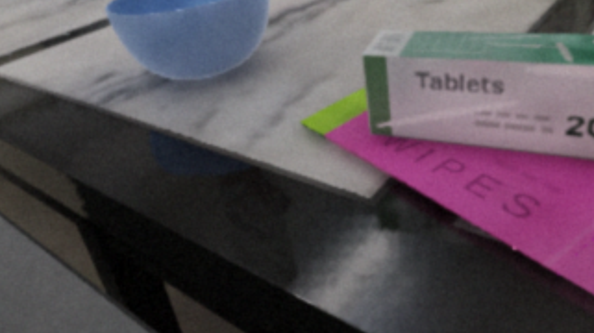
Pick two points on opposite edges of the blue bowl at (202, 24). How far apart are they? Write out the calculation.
Physical span ≈ 13.0 cm
Opposite edges: (118, 40), (268, 15)
Span in pixels = √((268 - 118)² + (40 - 15)²) = 152 px
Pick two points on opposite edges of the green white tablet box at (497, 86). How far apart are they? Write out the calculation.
Physical span ≈ 6.3 cm
Opposite edges: (495, 147), (499, 33)
Span in pixels = √((499 - 495)² + (147 - 33)²) = 114 px
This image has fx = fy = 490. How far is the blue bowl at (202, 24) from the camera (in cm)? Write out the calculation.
Distance from the camera = focal length · physical span / span in pixels = 490 · 13.0 / 152 = 41.9 cm
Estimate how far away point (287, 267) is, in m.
0.229
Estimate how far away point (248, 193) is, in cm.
28.6
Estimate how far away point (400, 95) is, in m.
0.283
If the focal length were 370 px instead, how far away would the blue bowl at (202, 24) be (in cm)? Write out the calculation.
Distance from the camera = focal length · physical span / span in pixels = 370 · 13.0 / 152 = 31.6 cm
